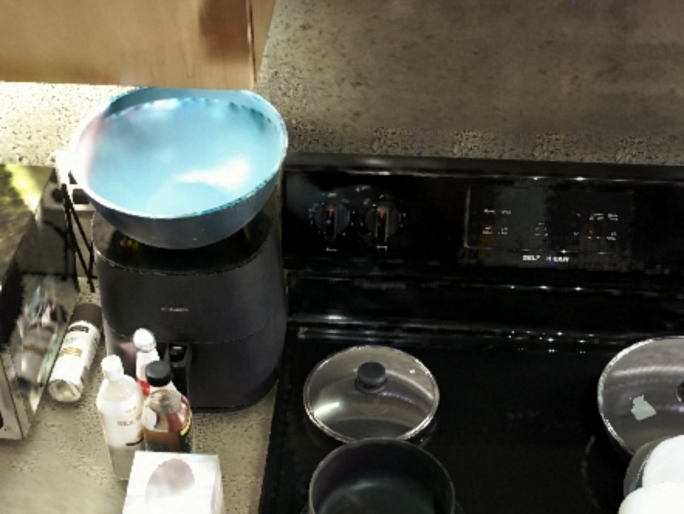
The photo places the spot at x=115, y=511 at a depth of 1.71 meters.
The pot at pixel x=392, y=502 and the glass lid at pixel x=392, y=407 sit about 0.15 meters from each other.
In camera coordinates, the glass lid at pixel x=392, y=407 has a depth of 1.73 meters.
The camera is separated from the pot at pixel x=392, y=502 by 1.63 meters.
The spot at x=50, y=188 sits 1.83 meters from the camera.
